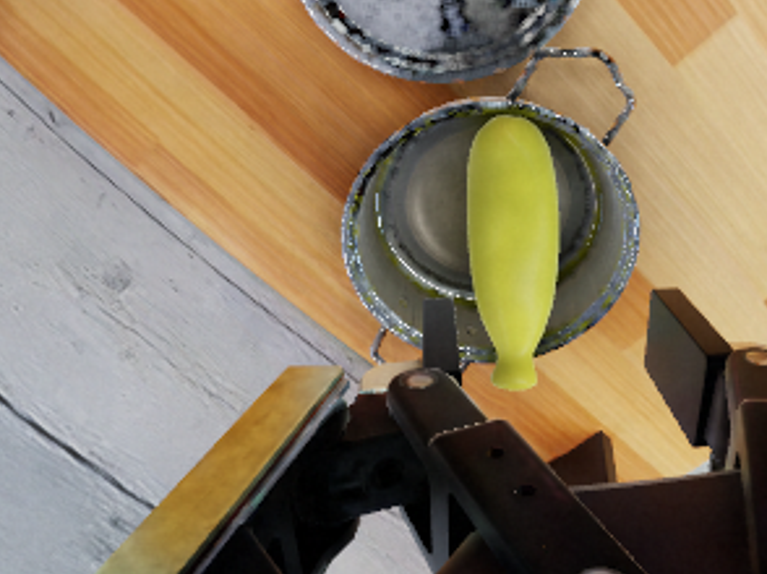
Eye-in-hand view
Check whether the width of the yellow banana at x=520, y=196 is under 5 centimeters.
Yep.

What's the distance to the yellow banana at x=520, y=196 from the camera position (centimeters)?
About 22.5 centimeters from the camera.

